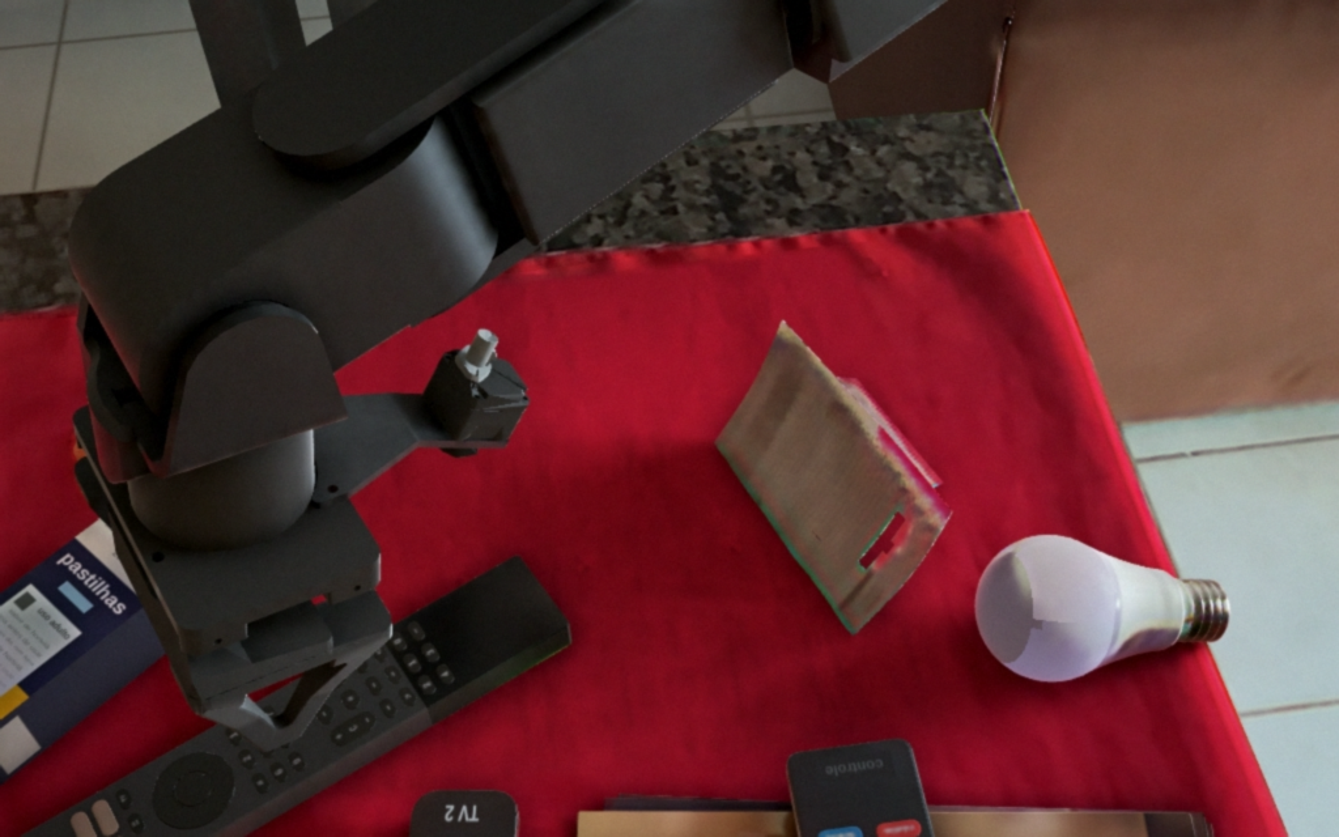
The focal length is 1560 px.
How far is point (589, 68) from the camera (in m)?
0.430
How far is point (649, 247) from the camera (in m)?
0.803
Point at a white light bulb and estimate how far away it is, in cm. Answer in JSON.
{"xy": [1097, 595], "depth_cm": 60.1}
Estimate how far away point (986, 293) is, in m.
0.773
